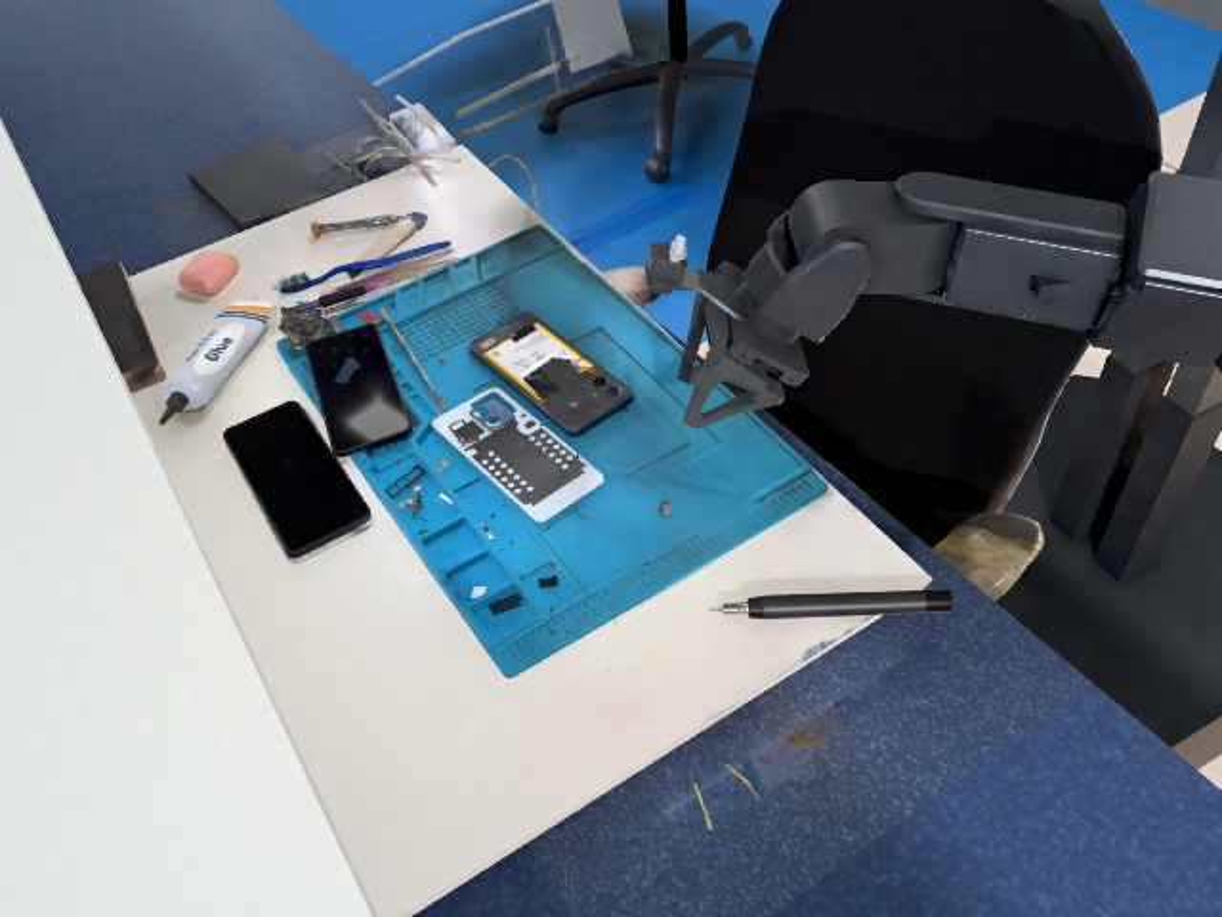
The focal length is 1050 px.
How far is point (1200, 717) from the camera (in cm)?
143.3
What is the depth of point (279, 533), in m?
0.853
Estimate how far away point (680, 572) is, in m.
0.807
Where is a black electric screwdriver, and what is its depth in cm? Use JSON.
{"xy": [921, 602], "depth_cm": 75.9}
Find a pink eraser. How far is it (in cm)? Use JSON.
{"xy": [218, 266], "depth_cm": 110.1}
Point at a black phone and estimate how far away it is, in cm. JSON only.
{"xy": [361, 358], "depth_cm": 98.7}
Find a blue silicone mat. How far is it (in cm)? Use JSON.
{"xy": [715, 482], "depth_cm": 86.8}
